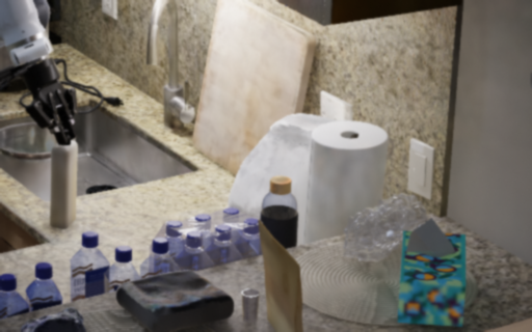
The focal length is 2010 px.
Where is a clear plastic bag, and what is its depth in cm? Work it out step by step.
Pixel: (373, 234)
Edges: (344, 252), (421, 203)
Size in pixels = sqrt((421 - 344)^2 + (252 - 203)^2) = 91 px
Actual size ≈ 17.5 cm
Distance from the camera = focal length * actual size / size in pixels = 2010 * 17.5 / 91 = 386.5 cm
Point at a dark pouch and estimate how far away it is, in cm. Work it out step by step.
Pixel: (195, 306)
Edges: (127, 311), (222, 289)
Size in pixels = sqrt((222 - 127)^2 + (311 - 289)^2) = 98 px
Actual size ≈ 17.3 cm
Distance from the camera = focal length * actual size / size in pixels = 2010 * 17.3 / 98 = 354.8 cm
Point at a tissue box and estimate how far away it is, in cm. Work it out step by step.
Pixel: (427, 247)
Edges: (430, 324), (436, 224)
Size in pixels = sqrt((436 - 430)^2 + (324 - 224)^2) = 100 px
Actual size ≈ 18.0 cm
Distance from the camera = focal length * actual size / size in pixels = 2010 * 18.0 / 100 = 361.8 cm
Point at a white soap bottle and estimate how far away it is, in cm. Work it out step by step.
Pixel: (69, 164)
Edges: (62, 229), (64, 145)
Size in pixels = sqrt((64 - 62)^2 + (229 - 145)^2) = 84 px
Actual size ≈ 18.4 cm
Distance from the camera = focal length * actual size / size in pixels = 2010 * 18.4 / 84 = 440.3 cm
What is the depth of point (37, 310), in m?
3.59
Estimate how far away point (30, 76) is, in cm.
411.6
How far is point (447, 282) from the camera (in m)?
3.55
